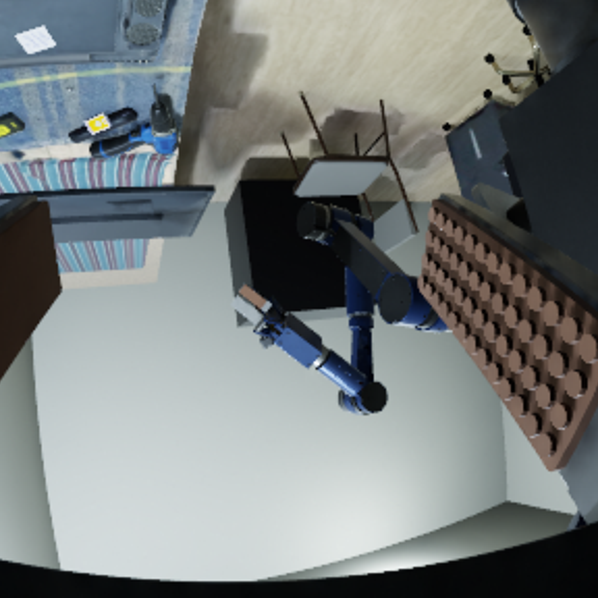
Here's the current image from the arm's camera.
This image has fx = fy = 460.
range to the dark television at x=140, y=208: 1321 millimeters
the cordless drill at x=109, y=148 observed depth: 950 millimeters
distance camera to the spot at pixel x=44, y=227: 75 millimeters
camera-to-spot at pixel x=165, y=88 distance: 834 millimeters
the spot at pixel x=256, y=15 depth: 1617 millimeters
